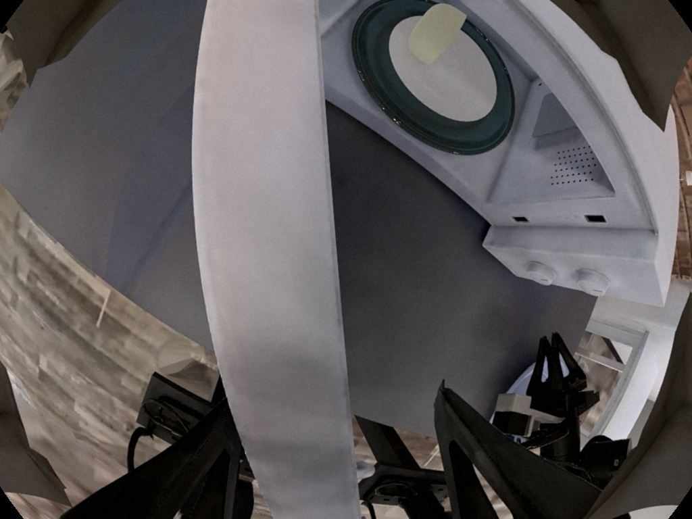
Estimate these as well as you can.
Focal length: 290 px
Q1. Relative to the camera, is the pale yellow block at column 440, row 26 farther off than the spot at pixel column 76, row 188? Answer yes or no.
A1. No

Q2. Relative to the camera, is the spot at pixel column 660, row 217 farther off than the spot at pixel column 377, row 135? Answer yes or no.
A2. No

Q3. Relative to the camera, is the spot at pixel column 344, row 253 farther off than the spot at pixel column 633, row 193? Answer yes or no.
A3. Yes

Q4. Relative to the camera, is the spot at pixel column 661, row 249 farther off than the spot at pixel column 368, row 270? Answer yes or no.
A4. No

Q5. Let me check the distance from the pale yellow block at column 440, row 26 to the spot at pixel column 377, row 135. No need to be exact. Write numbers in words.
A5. Six inches

